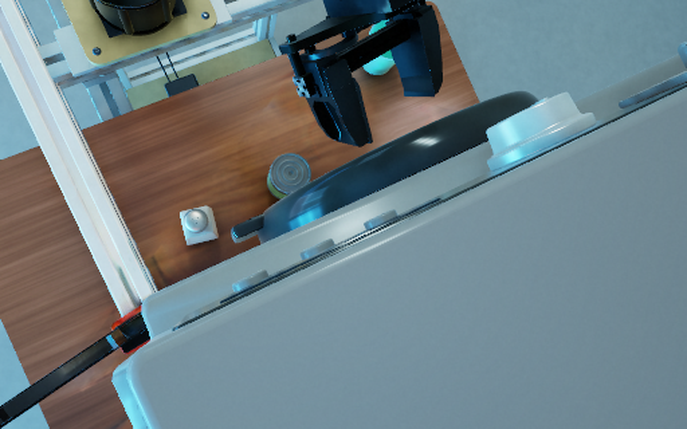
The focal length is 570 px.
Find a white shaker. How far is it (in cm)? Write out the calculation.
Position in the image: (197, 232)
Opposite edges: (183, 228), (214, 221)
Apparent size = sqrt((214 - 183)**2 + (228 - 221)**2) = 32 px
Actual size ~ 3.2 cm
Distance = focal length * actual size / apparent size = 570 * 3.2 / 32 = 57.0 cm
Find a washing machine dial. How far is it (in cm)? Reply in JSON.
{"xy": [507, 133], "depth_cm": 24.7}
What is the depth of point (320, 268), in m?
0.179
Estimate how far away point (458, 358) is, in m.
0.184
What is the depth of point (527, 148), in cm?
23.8
